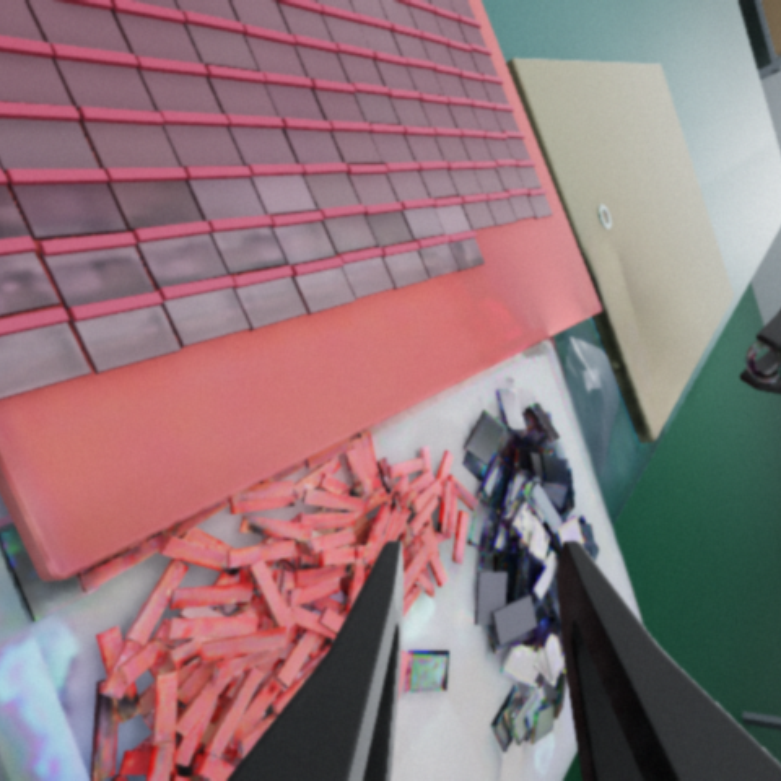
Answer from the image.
how far to the point at <75, 347> from the fingertips
Options: 36.7 centimetres | 15.0 centimetres | 23.4 centimetres
15.0 centimetres
Give the along-axis distance from the fingertip plane to the red strip @ <189, 601>.
Options: 4.7 centimetres | 2.5 centimetres
4.7 centimetres
how far do the fingers have to go forward to get to the point at <23, 318>
Options: 4.2 centimetres | 2.4 centimetres | 13.7 centimetres | 7.6 centimetres
7.6 centimetres
Tell me the along-axis distance from the gripper's tips to the point at <192, 671>.
Options: 2.9 centimetres | 1.6 centimetres
2.9 centimetres
How much do the fingers need to go left or right to get in line with the red strip @ <189, 601>?
Options: 10.1 centimetres right | 10.1 centimetres left
10.1 centimetres left
What is the lateral distance, with direction, from the gripper tips to the point at <192, 671>?
Options: 9.8 centimetres right | 9.8 centimetres left
9.8 centimetres left
